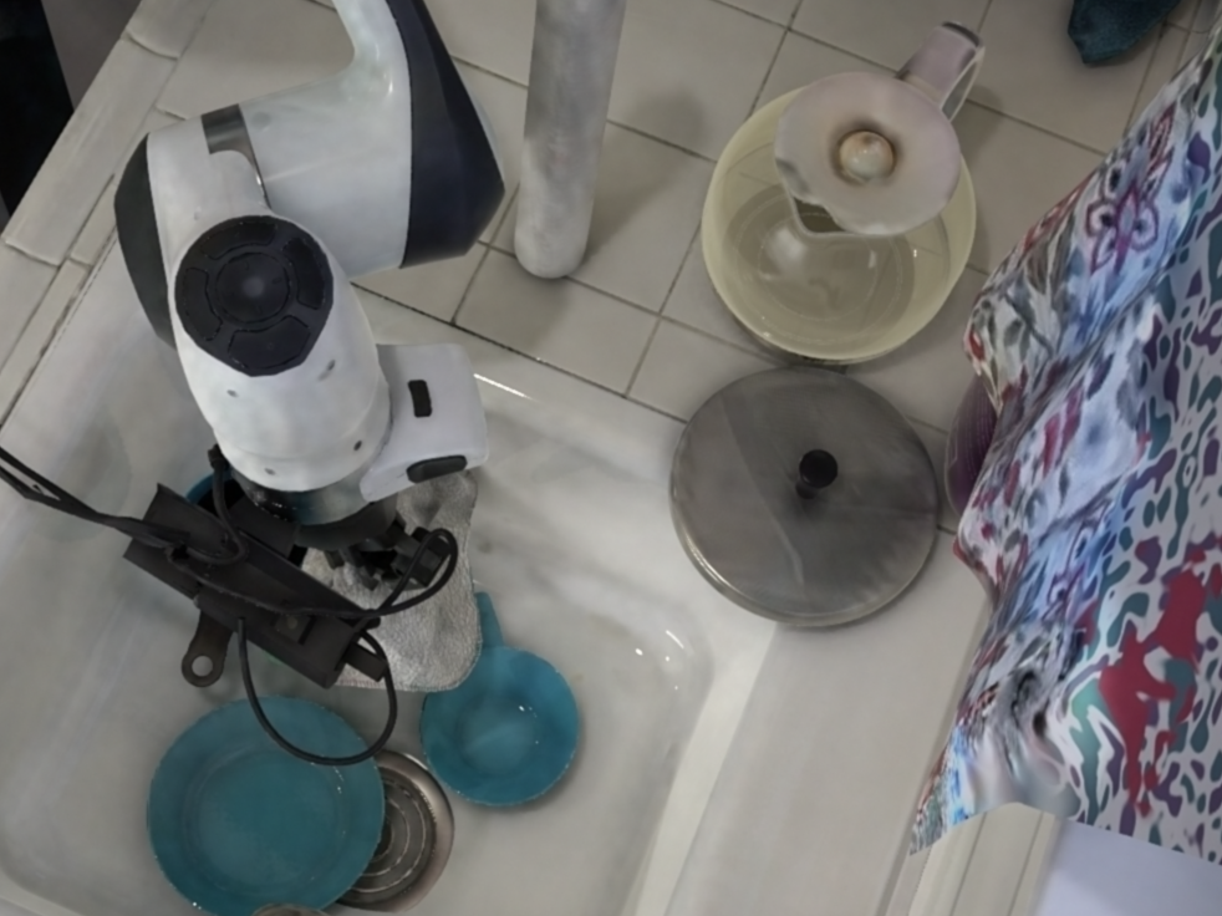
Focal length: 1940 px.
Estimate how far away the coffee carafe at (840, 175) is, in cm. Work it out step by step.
Physical span ≈ 16.6 cm
Opposite edges: (831, 364), (846, 72)
Span in pixels = sqrt((846 - 831)^2 + (364 - 72)^2) = 292 px
Depth = focal length * physical span / span in pixels = 1940 * 16.6 / 292 = 110.3 cm
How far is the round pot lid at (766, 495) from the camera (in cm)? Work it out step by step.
Physical span ≈ 15.5 cm
Opposite edges: (668, 495), (938, 495)
Span in pixels = 938 - 668 = 270 px
Depth = focal length * physical span / span in pixels = 1940 * 15.5 / 270 = 111.4 cm
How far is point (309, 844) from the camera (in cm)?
122.1
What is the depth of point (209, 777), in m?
1.228
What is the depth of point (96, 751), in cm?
123.0
